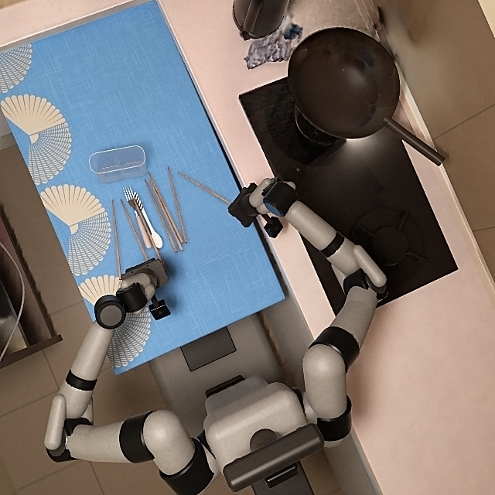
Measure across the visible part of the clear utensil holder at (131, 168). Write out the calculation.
Real size ≈ 16.2 cm
Opposite edges: (91, 169), (145, 159)
Size in pixels = √((145 - 91)² + (169 - 159)²) = 55 px
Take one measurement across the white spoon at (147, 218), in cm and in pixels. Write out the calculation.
Real size ≈ 17.4 cm
Opposite edges: (135, 192), (160, 247)
Size in pixels = √((160 - 135)² + (247 - 192)²) = 60 px
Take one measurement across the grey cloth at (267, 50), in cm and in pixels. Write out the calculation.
Real size ≈ 8.1 cm
Opposite edges: (259, 44), (282, 60)
Size in pixels = √((282 - 259)² + (60 - 44)²) = 28 px
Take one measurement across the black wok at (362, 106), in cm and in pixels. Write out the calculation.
Real size ≈ 25.5 cm
Opposite edges: (319, 130), (399, 86)
Size in pixels = √((399 - 319)² + (130 - 86)²) = 91 px
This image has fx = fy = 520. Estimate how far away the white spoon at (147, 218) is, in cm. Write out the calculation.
Distance from the camera = focal length · real size / size in pixels = 520 · 17.4 / 60 = 150.8 cm
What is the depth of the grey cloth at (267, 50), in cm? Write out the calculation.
Distance from the camera = focal length · real size / size in pixels = 520 · 8.1 / 28 = 150.4 cm
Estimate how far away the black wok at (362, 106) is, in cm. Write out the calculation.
Distance from the camera = focal length · real size / size in pixels = 520 · 25.5 / 91 = 145.7 cm
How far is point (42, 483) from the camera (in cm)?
211.8
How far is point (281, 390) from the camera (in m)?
1.048
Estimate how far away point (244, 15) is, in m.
1.476
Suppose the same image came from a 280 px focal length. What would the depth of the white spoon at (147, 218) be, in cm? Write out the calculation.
Distance from the camera = focal length · real size / size in pixels = 280 · 17.4 / 60 = 81.2 cm
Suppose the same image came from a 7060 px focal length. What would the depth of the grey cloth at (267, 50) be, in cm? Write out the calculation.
Distance from the camera = focal length · real size / size in pixels = 7060 · 8.1 / 28 = 2042.4 cm
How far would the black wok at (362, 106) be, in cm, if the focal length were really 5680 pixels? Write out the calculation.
Distance from the camera = focal length · real size / size in pixels = 5680 · 25.5 / 91 = 1591.6 cm
